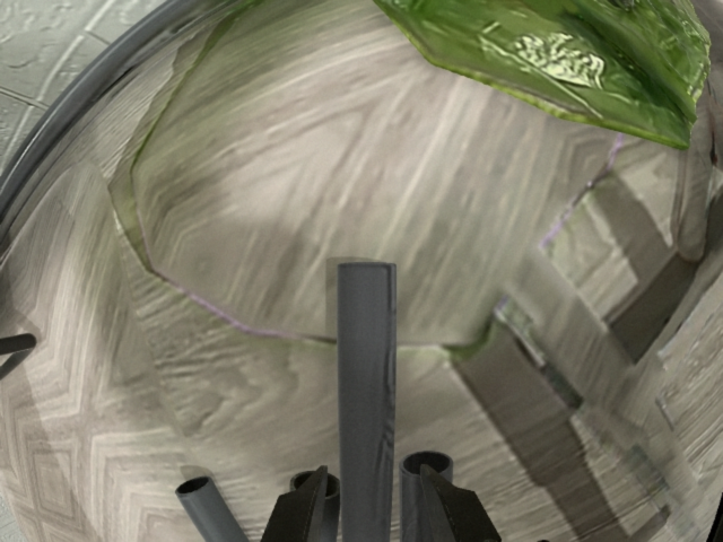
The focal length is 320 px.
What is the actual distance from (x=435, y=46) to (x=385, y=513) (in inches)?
10.17

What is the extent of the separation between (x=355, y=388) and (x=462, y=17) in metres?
0.222

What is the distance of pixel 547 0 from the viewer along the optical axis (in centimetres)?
14.4

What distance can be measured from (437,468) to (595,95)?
23.4 cm

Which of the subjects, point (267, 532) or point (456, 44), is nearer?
point (267, 532)

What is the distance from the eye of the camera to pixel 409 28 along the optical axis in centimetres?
15.5

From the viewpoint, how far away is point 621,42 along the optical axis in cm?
13.2

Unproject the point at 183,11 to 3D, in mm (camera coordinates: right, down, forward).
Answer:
(-137, -199, 158)

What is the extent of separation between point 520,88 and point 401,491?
0.224 meters

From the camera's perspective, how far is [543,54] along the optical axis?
142 millimetres

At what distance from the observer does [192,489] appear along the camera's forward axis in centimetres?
15.7

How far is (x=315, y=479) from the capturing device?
99mm

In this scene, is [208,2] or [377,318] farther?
[208,2]

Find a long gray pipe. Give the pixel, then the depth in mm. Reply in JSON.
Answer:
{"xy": [375, 410], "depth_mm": 127}

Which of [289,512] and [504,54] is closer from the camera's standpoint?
[289,512]

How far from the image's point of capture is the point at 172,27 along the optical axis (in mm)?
165

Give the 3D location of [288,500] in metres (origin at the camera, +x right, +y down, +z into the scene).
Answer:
(-0.023, 0.073, 0.081)

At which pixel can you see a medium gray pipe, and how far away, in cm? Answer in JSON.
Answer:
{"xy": [191, 496], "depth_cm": 13.8}

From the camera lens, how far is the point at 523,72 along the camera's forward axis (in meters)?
0.145
